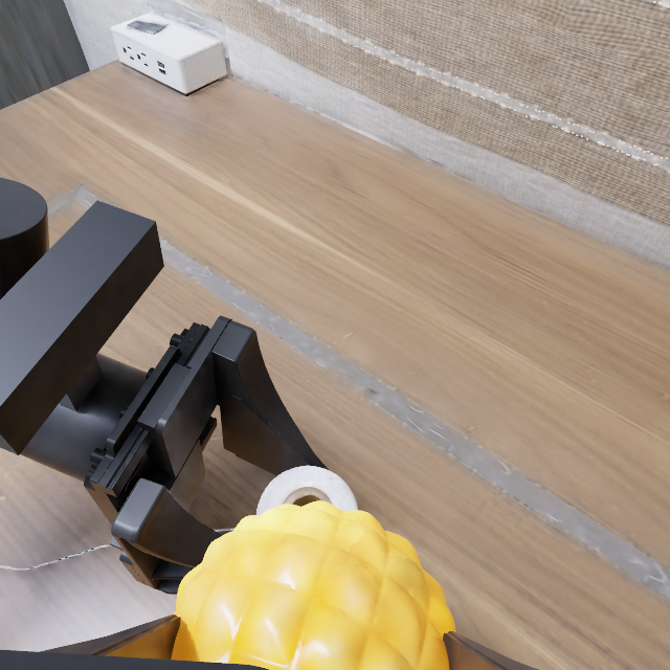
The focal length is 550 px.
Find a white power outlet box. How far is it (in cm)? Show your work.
Pixel: (151, 36)
Edge pixels: (109, 29), (223, 76)
Size in pixels = √((223 - 109)² + (76 - 29)²) = 123 px
True size ≈ 15.7 cm
Depth = focal length × true size / size in pixels = 550 × 15.7 / 123 = 70.2 cm
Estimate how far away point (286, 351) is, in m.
0.436
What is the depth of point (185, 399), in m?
0.222
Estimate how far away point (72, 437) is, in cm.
23.2
